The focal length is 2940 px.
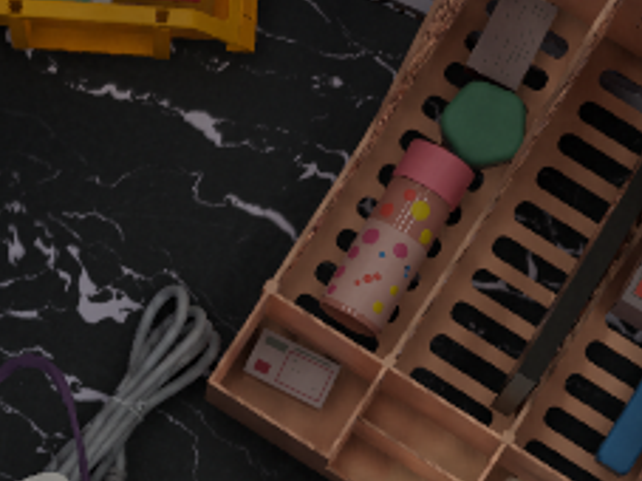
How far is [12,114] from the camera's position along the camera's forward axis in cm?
180.2

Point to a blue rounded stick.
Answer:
[640, 422]

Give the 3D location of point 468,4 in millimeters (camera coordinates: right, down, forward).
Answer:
(91, -147, 1825)

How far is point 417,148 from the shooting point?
5.803ft

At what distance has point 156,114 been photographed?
1807 mm

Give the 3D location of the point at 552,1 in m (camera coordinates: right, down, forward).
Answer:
(0.144, -0.149, 1.825)

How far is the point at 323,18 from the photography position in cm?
182.4

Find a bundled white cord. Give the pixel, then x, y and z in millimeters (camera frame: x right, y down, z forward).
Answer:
(171, 332), at (-89, 55, 1746)

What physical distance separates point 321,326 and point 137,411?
0.419 feet

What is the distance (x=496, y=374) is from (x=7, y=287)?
0.302 m

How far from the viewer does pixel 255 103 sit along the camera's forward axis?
5.942 feet

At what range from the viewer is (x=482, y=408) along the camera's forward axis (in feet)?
5.847

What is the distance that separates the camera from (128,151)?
1801mm

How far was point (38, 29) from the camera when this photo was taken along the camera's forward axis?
1808mm
